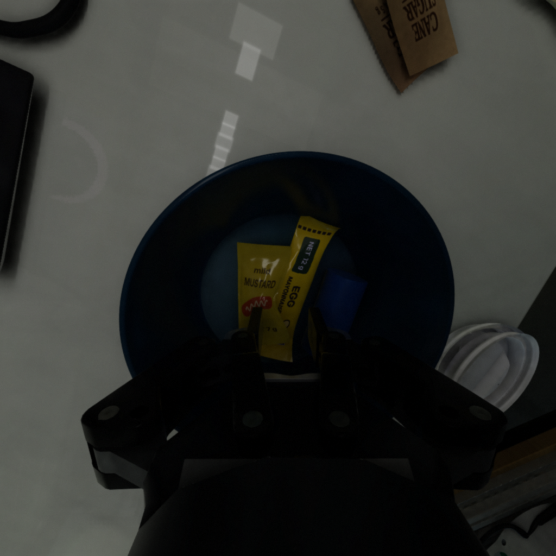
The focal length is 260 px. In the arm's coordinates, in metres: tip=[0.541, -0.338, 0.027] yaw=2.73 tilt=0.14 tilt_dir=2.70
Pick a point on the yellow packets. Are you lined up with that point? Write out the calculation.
Yellow packets: at (287, 297)
Going straight down, the gripper lands at: (282, 311)
Error right in the image: about 0.003 m
Error up in the image: about 0.010 m
Image right, in the arm's axes = (cos(yaw), sin(yaw)) = (cos(2.73), sin(2.73)) = (-0.916, 0.400)
Image up, in the arm's axes = (-sin(yaw), cos(yaw)) = (-0.400, -0.916)
Move = error right * image right + error up * image up = 0.003 * (-0.916, 0.400) + 0.010 * (-0.400, -0.916) = (-0.007, -0.008) m
Goal = tip + move = (0.541, -0.338) + (-0.007, -0.008) = (0.534, -0.346) m
Distance to move = sqrt((-0.007)^2 + (-0.008)^2) = 0.011 m
Lined up (within 0.02 m)? 0.011 < 0.02, so yes
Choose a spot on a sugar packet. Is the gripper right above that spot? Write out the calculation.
Sugar packet: at (435, 43)
Going straight down, the gripper lands at: (282, 311)
Error right in the image: about 0.093 m
Error up in the image: about 0.168 m
Image right, in the arm's axes = (cos(yaw), sin(yaw)) = (cos(2.73), sin(2.73)) = (-0.916, 0.400)
Image up, in the arm's axes = (-sin(yaw), cos(yaw)) = (-0.400, -0.916)
Move = error right * image right + error up * image up = 0.093 * (-0.916, 0.400) + 0.168 * (-0.400, -0.916) = (-0.152, -0.117) m
Goal = tip + move = (0.541, -0.338) + (-0.152, -0.117) = (0.389, -0.455) m
Distance to move = sqrt((-0.152)^2 + (-0.117)^2) = 0.192 m
Lined up (within 0.02 m)? 0.192 >= 0.02, so no
